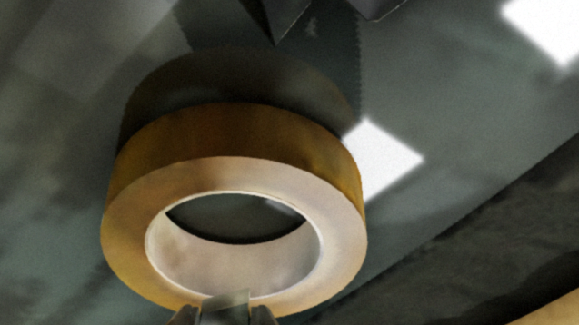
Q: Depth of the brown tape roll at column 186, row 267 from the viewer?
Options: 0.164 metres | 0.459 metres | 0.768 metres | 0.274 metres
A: 0.164 metres
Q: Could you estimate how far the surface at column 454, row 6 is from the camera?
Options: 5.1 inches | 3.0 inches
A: 5.1 inches
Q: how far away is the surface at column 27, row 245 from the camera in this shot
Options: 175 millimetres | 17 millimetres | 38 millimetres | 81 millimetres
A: 175 millimetres
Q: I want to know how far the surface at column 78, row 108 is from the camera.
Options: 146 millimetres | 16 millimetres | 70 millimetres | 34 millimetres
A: 146 millimetres
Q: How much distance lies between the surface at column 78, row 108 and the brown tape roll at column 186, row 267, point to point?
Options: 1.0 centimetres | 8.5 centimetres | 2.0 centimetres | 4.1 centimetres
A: 4.1 centimetres
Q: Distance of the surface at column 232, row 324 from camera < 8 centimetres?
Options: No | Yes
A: No
